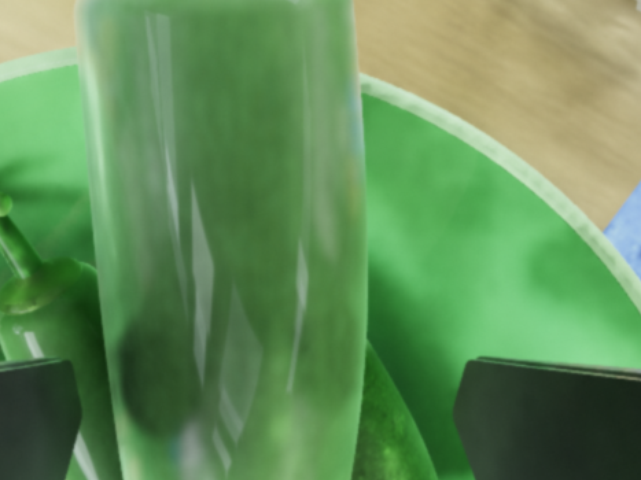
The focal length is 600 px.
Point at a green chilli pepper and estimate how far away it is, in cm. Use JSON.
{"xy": [224, 202], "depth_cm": 5.4}
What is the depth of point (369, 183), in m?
0.11
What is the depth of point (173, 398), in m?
0.06
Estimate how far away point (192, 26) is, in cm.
4.9
